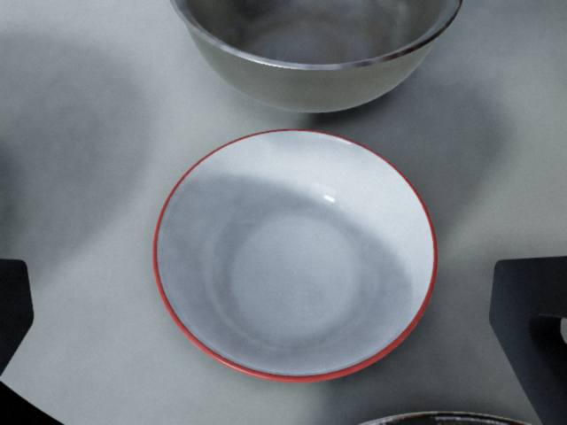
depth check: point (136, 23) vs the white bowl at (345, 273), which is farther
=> Point (136, 23)
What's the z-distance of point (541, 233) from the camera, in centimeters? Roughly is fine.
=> 17 cm
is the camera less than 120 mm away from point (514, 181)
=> No
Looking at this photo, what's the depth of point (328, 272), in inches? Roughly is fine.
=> 6 in
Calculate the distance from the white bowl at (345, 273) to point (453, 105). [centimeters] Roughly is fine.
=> 11 cm
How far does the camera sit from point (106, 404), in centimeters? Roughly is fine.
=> 14 cm
